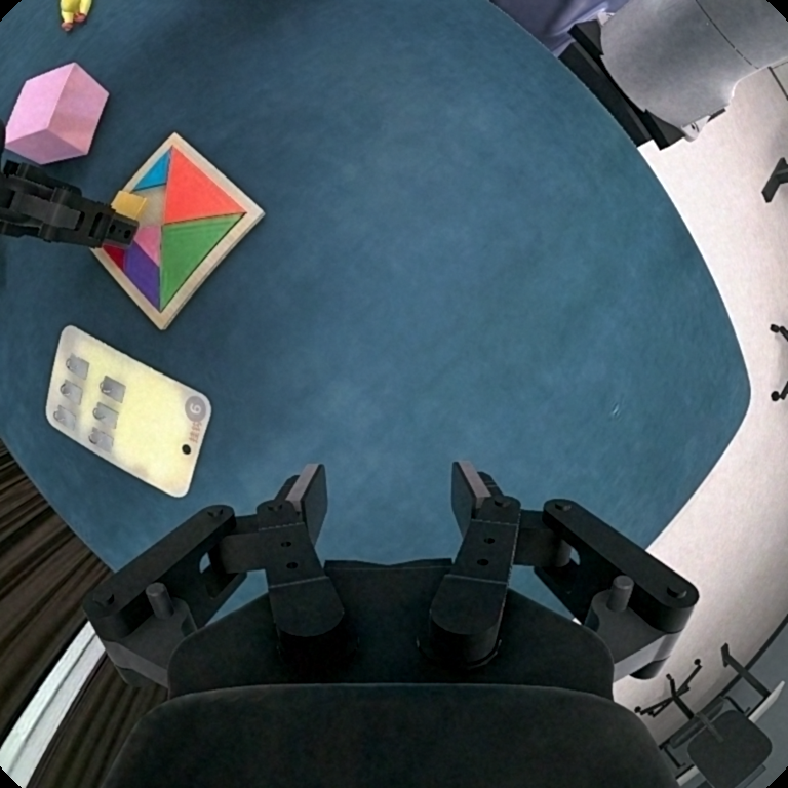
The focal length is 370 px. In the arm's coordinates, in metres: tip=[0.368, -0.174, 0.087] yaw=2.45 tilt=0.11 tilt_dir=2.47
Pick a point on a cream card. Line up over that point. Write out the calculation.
Cream card: at (146, 415)
Where the gripper would land: (370, 412)
Gap right in the picture ≈ -0.188 m
Gap up in the picture ≈ 0.005 m
Picture right, in the arm's axes = (cos(yaw), sin(yaw)) = (cos(2.45), sin(2.45)) = (-0.770, 0.638)
Picture up, in the arm's axes = (-sin(yaw), cos(yaw)) = (-0.638, -0.770)
Move = gap right × picture right + gap up × picture up = -0.188 × (-0.770, 0.638) + 0.005 × (-0.638, -0.770) = (0.142, -0.124) m
New position = tip + move = (0.368, -0.174) + (0.142, -0.124) = (0.510, -0.298) m
Length of the move = √(0.142² + (-0.124)²) = 0.189 m
Lined up before the move (within 0.02 m)? 0.189 ≥ 0.02, so no
